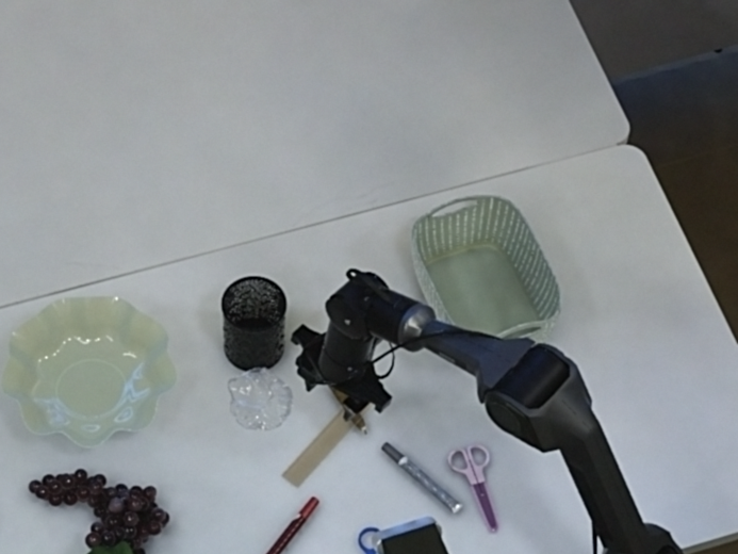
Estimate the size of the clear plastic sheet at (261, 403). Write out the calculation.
True span ≈ 8.4 cm
Edge pixels: (258, 367), (264, 430)
Apparent span = √((264 - 258)² + (430 - 367)²) = 63 px
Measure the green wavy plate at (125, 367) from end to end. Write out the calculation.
True span ≈ 21.5 cm
Edge pixels: (9, 397), (169, 340)
Apparent span = √((169 - 9)² + (397 - 340)²) = 170 px
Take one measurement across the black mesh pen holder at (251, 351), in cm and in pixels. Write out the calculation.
True span ≈ 8.0 cm
Edge pixels: (222, 323), (285, 323)
Apparent span = 285 - 222 = 63 px
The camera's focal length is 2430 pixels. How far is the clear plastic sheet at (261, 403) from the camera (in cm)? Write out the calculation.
Depth = focal length · true span / apparent span = 2430 · 8.4 / 63 = 324.0 cm
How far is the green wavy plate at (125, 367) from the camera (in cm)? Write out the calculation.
Depth = focal length · true span / apparent span = 2430 · 21.5 / 170 = 307.3 cm
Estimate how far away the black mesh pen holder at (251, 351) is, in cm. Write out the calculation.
Depth = focal length · true span / apparent span = 2430 · 8.0 / 63 = 308.6 cm
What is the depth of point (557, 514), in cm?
304.3
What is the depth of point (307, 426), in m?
3.096
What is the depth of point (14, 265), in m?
3.206
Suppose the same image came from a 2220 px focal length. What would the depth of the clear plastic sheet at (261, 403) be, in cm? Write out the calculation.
Depth = focal length · true span / apparent span = 2220 · 8.4 / 63 = 296.0 cm
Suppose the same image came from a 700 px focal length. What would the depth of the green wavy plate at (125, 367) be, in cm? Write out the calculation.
Depth = focal length · true span / apparent span = 700 · 21.5 / 170 = 88.5 cm
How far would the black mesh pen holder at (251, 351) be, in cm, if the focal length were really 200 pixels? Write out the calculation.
Depth = focal length · true span / apparent span = 200 · 8.0 / 63 = 25.4 cm
